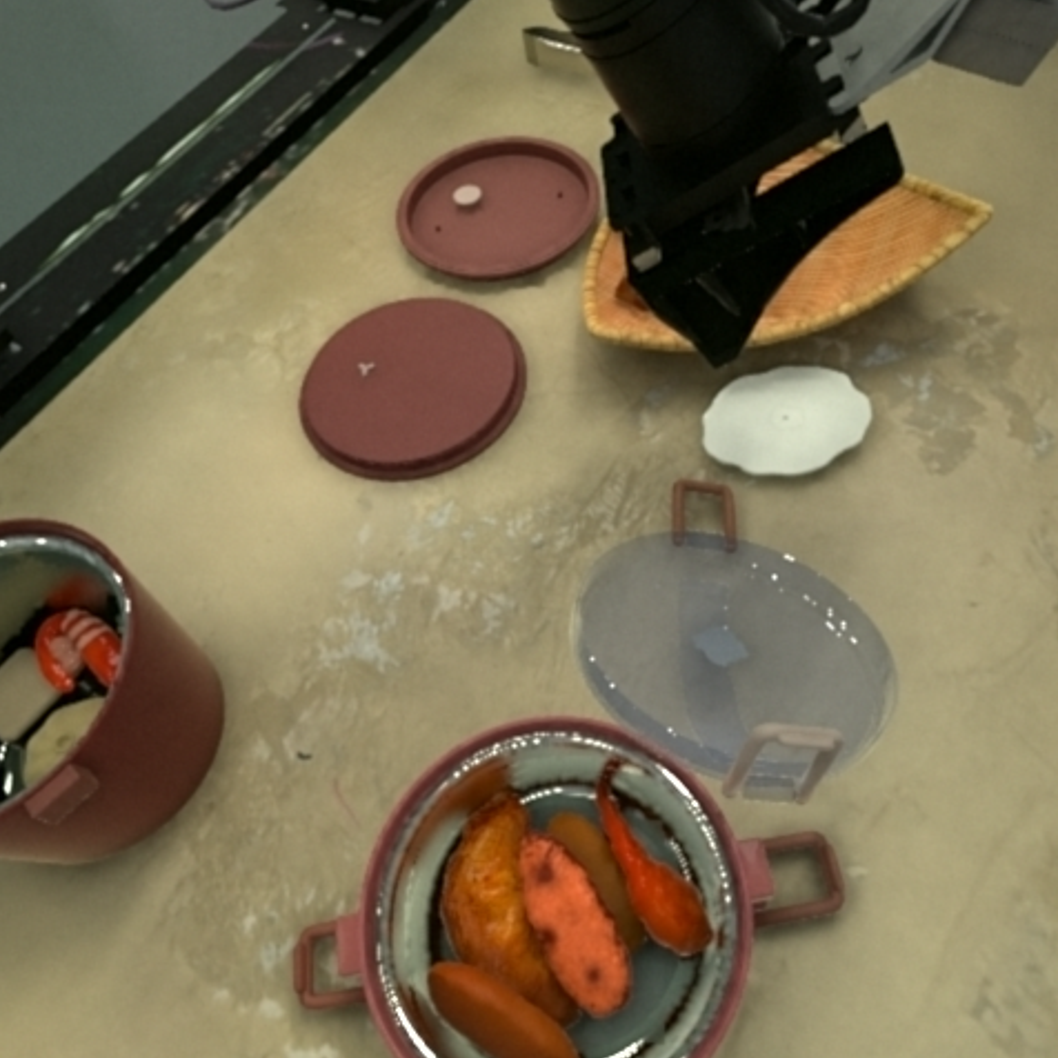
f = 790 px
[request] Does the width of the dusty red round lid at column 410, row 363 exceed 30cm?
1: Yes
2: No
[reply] 2
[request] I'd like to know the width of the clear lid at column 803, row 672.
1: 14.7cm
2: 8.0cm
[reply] 1
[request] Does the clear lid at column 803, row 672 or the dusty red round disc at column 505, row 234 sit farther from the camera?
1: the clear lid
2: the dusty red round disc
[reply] 2
